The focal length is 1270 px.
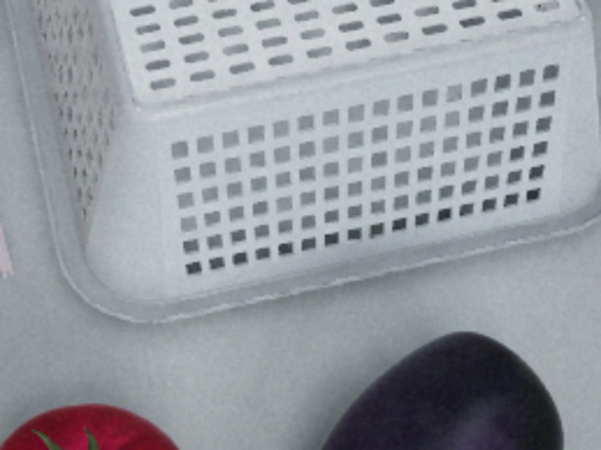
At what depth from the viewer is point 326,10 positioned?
0.512m

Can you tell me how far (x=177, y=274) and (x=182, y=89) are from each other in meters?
0.093

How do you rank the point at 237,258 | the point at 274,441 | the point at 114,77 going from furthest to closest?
the point at 237,258
the point at 274,441
the point at 114,77

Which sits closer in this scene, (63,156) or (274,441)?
(274,441)

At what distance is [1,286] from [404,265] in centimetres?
18.0

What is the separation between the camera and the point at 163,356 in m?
0.544

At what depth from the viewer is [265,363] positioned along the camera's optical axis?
1.788 feet

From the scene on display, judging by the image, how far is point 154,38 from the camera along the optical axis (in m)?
0.501

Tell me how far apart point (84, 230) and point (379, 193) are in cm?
13.1

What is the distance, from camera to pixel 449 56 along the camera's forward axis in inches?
19.82

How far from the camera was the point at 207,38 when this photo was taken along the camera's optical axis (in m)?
0.502

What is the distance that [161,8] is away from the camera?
509mm

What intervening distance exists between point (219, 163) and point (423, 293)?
0.118 meters

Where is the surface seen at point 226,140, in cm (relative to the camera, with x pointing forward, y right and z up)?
(60.3, -3.5, 4.0)

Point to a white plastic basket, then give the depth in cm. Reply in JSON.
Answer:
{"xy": [590, 154], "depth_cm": 57.1}

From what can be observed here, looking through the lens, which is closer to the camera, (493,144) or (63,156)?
(493,144)

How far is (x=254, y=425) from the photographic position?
0.530 meters

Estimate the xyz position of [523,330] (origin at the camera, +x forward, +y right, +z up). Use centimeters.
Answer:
(55.9, 9.6, -4.6)
